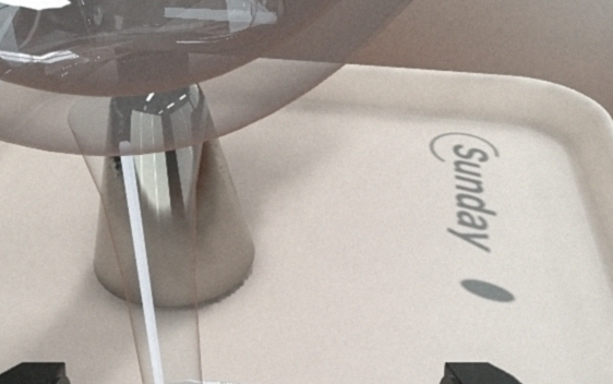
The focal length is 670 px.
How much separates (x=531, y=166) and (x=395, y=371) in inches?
4.28

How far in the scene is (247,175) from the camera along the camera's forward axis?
22.6 cm

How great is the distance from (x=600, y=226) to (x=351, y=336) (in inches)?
3.45

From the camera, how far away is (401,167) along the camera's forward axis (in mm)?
233

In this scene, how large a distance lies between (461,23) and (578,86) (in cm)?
8.2

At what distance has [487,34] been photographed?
34.8cm

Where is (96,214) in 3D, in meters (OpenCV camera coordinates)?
(-0.065, 0.007, 0.204)

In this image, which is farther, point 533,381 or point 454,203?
point 454,203

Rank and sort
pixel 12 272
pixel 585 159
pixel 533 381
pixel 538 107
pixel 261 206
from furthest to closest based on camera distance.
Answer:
pixel 538 107
pixel 585 159
pixel 261 206
pixel 12 272
pixel 533 381

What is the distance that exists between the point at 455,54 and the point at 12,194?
211 millimetres

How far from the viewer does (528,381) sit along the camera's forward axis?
0.157 metres

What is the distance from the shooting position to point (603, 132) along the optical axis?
229mm

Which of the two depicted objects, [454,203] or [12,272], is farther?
[454,203]

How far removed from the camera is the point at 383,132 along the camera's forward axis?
25.3 centimetres

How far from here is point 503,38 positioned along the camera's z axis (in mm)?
344

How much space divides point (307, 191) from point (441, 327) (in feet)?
0.225

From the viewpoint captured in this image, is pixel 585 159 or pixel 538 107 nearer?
pixel 585 159

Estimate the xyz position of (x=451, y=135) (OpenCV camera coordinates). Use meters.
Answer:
(0.052, -0.020, 0.252)

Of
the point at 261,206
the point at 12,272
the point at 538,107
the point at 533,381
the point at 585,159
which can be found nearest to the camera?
the point at 533,381

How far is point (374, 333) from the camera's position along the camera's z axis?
0.548ft

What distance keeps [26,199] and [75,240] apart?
30 mm

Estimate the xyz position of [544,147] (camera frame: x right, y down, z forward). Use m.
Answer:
(0.084, -0.015, 0.247)

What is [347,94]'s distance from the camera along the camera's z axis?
0.871ft
